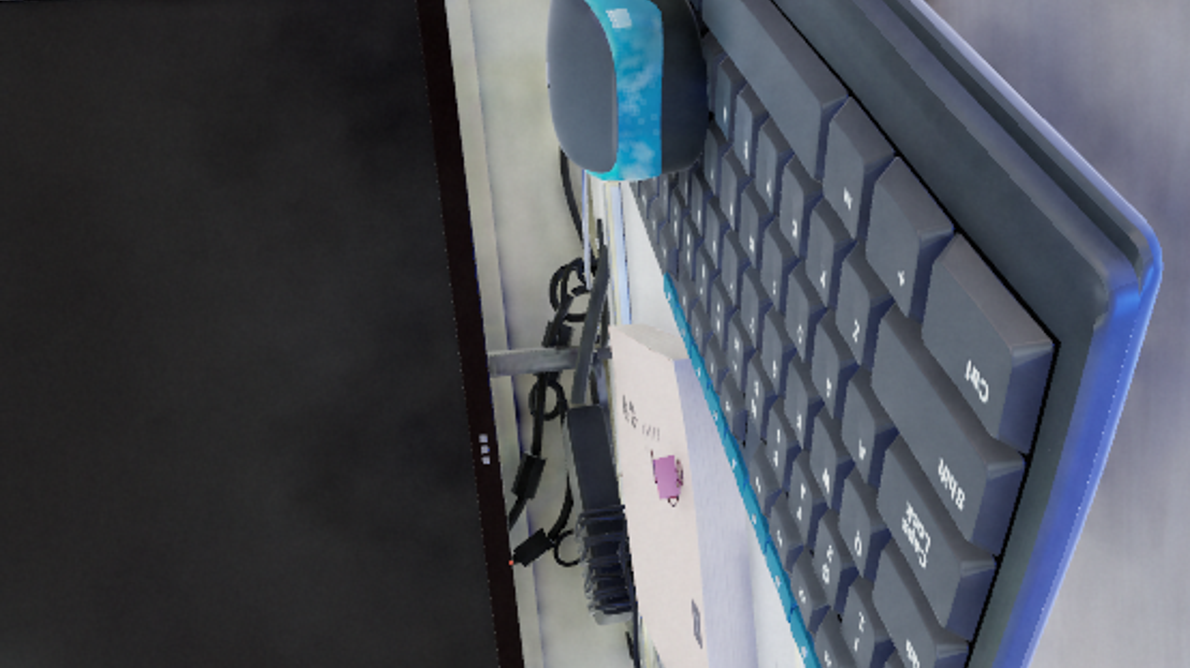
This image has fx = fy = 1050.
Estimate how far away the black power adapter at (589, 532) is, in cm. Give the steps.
True span ≈ 13.6 cm
Edge pixels: (583, 406), (593, 616)
Span in pixels = √((593 - 583)² + (616 - 406)²) = 210 px
Depth = focal length × true span / span in pixels = 1050 × 13.6 / 210 = 68.0 cm
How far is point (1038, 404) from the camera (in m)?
0.136
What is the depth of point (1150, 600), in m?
0.242
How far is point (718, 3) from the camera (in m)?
0.251
